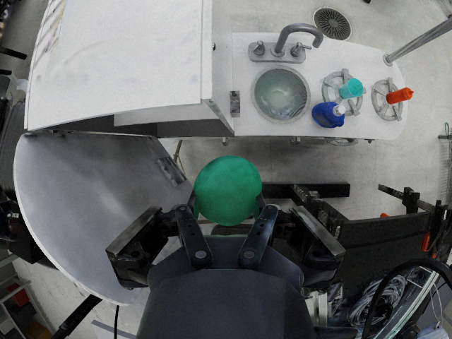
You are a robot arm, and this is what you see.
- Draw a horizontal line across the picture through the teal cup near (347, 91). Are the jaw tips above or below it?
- below
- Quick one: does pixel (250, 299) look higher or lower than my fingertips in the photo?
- lower
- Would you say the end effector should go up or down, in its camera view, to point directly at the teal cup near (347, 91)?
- up
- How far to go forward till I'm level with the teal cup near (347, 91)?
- approximately 28.6 cm
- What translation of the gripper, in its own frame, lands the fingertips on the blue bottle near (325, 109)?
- right 22.5 cm, then up 8.4 cm, then forward 26.1 cm
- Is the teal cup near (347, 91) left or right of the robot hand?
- right
